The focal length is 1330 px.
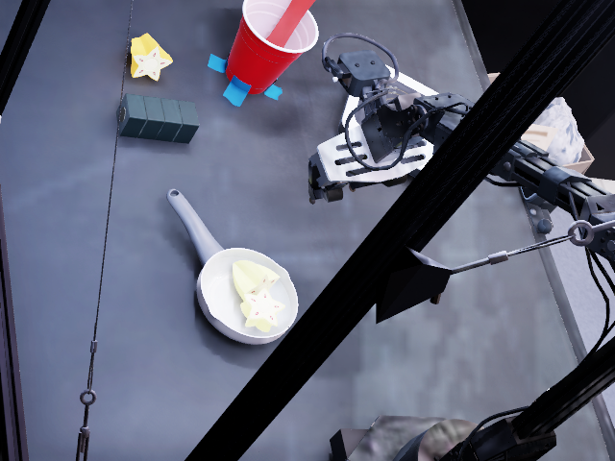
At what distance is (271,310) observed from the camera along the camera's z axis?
4.790ft

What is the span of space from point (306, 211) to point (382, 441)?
1.086 feet

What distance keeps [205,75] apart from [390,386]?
0.463m

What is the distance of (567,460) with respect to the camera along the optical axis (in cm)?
157.1

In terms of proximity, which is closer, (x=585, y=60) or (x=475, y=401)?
(x=585, y=60)

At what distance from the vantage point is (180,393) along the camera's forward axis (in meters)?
1.388

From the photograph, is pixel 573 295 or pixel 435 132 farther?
pixel 573 295

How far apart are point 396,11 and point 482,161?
129.7 cm

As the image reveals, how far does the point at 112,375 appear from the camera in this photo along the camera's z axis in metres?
1.365

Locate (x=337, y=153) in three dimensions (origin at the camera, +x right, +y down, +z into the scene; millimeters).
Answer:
(32, -82, 1406)

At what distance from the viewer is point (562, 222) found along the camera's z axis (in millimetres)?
3016

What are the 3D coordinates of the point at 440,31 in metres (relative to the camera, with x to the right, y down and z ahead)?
(0.194, -0.291, 1.941)

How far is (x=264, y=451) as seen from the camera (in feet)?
4.565

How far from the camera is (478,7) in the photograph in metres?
2.903

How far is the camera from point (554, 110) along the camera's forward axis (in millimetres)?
2798

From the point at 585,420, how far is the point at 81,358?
0.635m

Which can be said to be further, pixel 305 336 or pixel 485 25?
pixel 485 25
